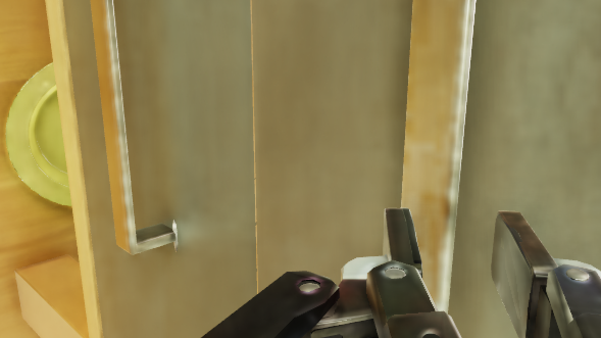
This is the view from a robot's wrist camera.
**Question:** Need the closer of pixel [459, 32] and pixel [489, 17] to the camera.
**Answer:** Pixel [459, 32].

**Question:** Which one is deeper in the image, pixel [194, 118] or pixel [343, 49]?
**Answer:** Pixel [194, 118].

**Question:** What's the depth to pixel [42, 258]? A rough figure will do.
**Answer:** 0.71 m.

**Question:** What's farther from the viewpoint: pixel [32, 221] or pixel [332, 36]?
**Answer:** Pixel [32, 221].

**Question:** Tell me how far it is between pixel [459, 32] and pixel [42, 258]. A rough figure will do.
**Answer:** 0.67 m.

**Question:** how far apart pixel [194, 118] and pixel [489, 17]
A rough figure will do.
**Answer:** 0.20 m.

